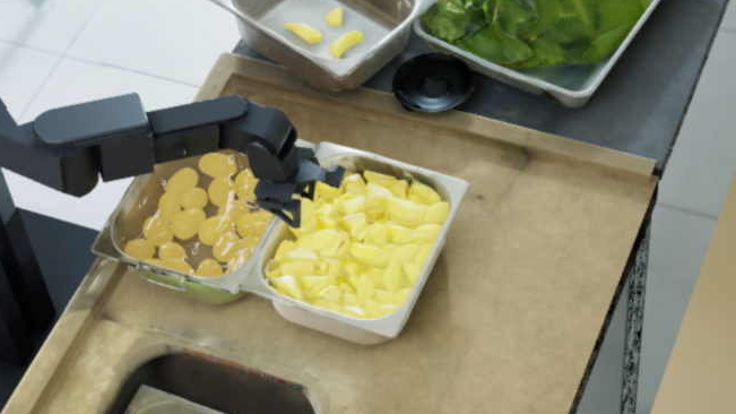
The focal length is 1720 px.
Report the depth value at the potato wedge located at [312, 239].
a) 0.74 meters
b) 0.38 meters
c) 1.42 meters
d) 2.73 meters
d
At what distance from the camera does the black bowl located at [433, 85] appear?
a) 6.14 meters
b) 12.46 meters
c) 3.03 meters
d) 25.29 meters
c
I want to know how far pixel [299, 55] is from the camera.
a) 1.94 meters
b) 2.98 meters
b
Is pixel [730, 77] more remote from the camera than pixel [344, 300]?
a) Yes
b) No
a
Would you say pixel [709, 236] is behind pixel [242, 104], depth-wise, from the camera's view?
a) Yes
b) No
a
